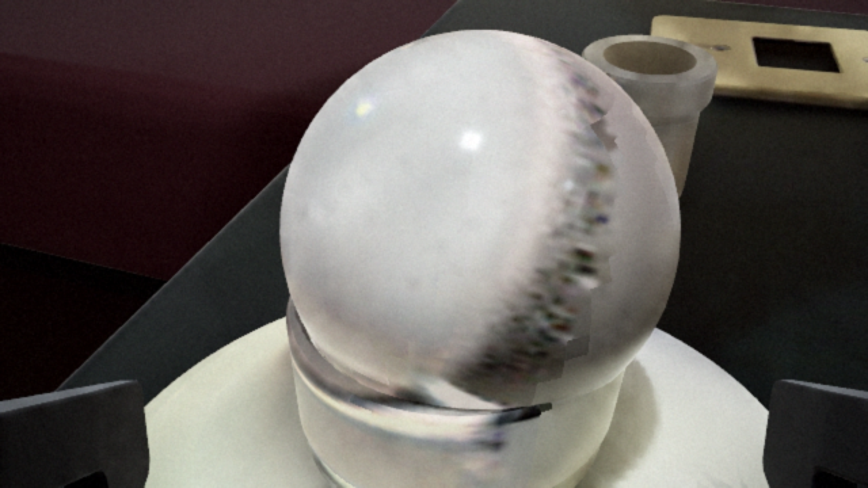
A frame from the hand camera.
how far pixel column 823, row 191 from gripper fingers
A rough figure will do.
From the fingertips, the distance to pixel column 823, row 191 comes to 20 cm.
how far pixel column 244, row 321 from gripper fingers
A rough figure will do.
From the fingertips, the distance to pixel column 244, row 321 comes to 11 cm.
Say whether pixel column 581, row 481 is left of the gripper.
no
